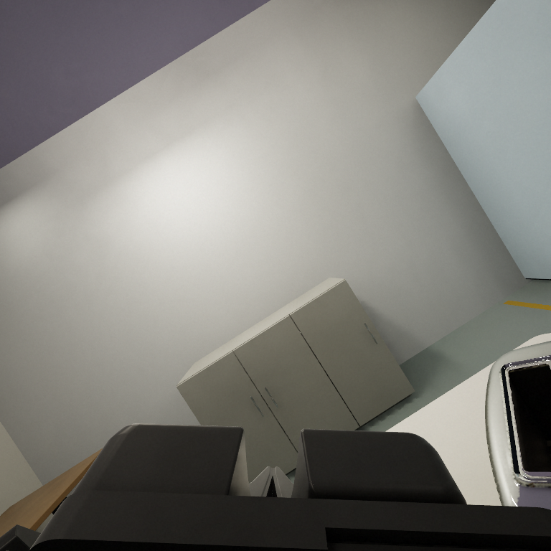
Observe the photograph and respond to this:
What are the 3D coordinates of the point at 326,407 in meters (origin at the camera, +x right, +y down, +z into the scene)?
(0.304, 0.796, 1.790)

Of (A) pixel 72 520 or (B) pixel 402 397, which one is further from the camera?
(B) pixel 402 397

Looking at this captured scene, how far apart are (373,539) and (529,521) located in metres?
0.017

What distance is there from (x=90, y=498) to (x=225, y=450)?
0.053ft

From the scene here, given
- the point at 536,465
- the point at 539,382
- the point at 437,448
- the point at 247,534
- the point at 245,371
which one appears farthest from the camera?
the point at 245,371

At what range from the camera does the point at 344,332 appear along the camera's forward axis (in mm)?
1786

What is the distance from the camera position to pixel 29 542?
0.371m

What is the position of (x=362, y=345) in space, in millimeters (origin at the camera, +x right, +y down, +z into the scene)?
(524, 421, 1790)

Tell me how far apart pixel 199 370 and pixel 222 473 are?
1.888 meters

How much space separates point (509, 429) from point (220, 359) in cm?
162.0

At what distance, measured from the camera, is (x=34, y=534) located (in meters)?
0.398

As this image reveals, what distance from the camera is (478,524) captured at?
0.032 meters

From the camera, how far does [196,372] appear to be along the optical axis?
5.868 feet

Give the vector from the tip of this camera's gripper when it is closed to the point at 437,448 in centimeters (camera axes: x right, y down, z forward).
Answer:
(29.6, 22.1, 40.3)

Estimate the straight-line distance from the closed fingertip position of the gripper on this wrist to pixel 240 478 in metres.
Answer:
0.113

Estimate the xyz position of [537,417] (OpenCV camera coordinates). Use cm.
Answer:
(31.8, 17.2, 36.2)

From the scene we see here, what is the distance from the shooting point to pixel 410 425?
629 mm

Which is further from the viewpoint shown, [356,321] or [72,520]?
[356,321]

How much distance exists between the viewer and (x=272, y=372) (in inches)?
70.06

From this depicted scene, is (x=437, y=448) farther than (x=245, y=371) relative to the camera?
No

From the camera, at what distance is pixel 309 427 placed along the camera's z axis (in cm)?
179.0

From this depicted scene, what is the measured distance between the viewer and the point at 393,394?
1799mm

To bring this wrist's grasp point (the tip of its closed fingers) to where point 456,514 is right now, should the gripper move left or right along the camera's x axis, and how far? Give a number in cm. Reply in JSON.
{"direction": "right", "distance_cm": 2.2}

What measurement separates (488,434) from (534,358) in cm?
11.8

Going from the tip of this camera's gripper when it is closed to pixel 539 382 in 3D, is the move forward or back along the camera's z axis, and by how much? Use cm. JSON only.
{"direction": "forward", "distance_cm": 20.9}

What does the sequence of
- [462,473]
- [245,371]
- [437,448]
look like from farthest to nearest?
1. [245,371]
2. [437,448]
3. [462,473]

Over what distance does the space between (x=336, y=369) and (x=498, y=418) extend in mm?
1541
